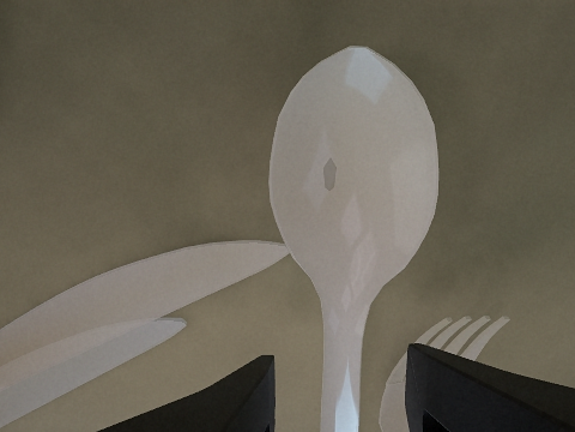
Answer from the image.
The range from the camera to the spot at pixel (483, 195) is 11 centimetres.
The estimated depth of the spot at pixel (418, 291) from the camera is 12 centimetres.
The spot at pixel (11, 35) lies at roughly 8 centimetres from the camera.
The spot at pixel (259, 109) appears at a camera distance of 9 centimetres.
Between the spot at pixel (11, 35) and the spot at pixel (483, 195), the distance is 9 centimetres.
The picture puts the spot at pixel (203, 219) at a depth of 10 centimetres.
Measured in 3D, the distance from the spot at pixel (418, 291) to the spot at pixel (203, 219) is 5 centimetres.
